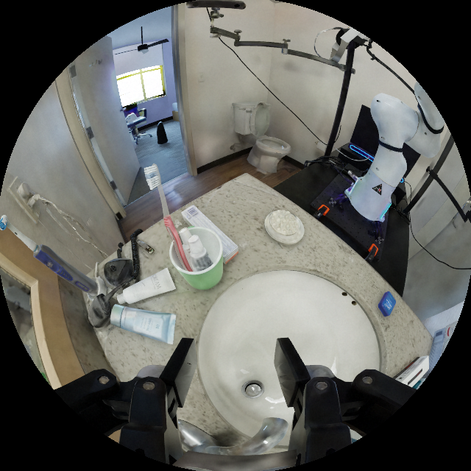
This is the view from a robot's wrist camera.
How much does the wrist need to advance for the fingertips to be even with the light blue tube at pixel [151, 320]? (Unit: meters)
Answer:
0.144 m.
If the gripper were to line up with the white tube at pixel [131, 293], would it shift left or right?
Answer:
Left.
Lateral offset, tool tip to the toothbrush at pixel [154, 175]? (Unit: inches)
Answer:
Left: 3.6 in.
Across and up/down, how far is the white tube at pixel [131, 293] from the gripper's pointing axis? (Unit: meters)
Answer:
Left: 0.179 m, down: 0.025 m.
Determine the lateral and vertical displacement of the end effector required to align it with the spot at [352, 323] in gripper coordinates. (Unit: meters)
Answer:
Right: 0.286 m, down: 0.138 m.
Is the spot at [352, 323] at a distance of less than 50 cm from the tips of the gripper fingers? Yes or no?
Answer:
Yes.
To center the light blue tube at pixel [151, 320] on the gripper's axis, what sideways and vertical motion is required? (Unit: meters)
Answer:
Left: 0.138 m, down: 0.066 m.
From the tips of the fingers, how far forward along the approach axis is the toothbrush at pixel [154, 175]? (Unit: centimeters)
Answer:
7.5 cm.
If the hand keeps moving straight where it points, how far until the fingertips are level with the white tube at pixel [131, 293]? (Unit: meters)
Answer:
0.151 m.
